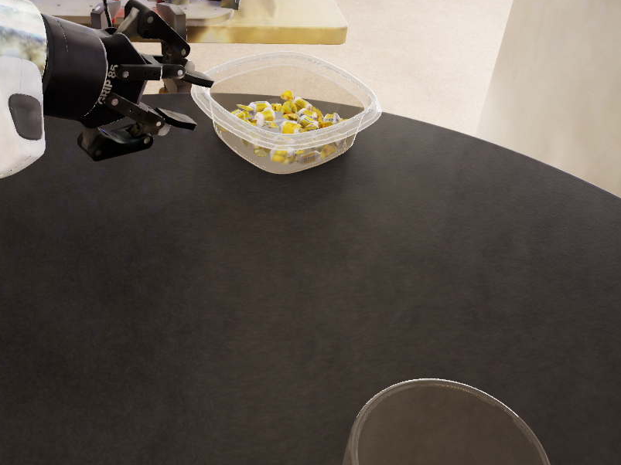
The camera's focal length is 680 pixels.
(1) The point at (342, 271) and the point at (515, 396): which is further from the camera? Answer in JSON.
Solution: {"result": "point at (342, 271)"}
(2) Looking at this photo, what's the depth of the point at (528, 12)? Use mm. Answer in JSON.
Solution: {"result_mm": 1483}
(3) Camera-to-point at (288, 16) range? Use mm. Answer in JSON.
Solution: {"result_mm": 949}
